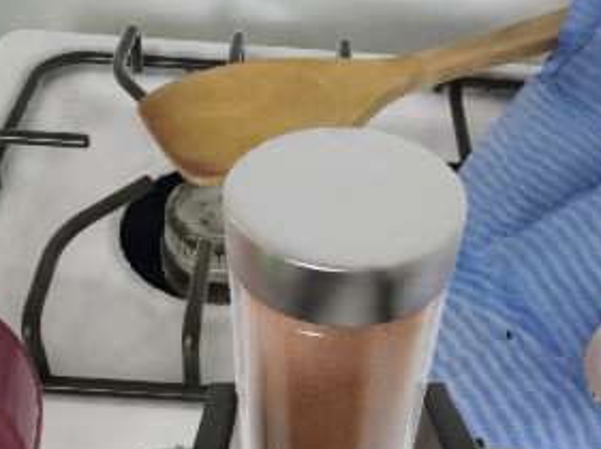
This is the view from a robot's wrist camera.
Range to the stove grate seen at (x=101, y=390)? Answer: That's 266 mm.
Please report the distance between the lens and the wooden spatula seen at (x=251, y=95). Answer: That's 343 mm.
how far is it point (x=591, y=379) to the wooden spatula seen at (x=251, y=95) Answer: roughly 197 mm
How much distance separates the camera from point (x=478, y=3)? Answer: I'd estimate 515 mm.
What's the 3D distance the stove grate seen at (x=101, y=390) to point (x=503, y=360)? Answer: It comes to 147 mm.
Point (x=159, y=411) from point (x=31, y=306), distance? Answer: That's roughly 60 mm.
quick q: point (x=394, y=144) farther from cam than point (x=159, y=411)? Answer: No
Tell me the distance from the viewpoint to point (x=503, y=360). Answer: Roughly 257 mm.
